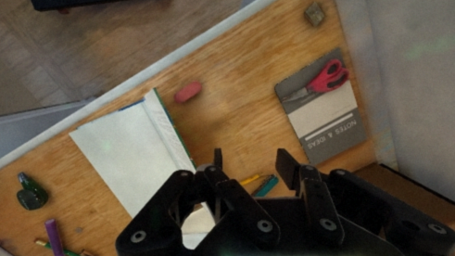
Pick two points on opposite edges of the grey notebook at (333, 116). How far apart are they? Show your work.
True span ≈ 13.0 cm
Edge pixels: (296, 134), (356, 105)
Span in the image = √((356 - 296)² + (134 - 105)²) = 67 px
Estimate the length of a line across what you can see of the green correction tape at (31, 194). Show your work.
True span ≈ 5.3 cm
Edge pixels: (19, 202), (37, 183)
Span in the image = √((37 - 19)² + (202 - 183)²) = 26 px
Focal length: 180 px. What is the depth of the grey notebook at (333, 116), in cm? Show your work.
Depth = focal length × true span / span in the image = 180 × 13.0 / 67 = 34.9 cm
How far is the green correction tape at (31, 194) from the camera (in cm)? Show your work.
Depth = focal length × true span / span in the image = 180 × 5.3 / 26 = 36.7 cm
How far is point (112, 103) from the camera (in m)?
0.33
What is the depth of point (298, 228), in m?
0.08
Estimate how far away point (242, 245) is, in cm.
6.8
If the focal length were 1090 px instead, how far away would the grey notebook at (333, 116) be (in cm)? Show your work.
Depth = focal length × true span / span in the image = 1090 × 13.0 / 67 = 211.5 cm
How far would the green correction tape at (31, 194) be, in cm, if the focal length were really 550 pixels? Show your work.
Depth = focal length × true span / span in the image = 550 × 5.3 / 26 = 112.1 cm
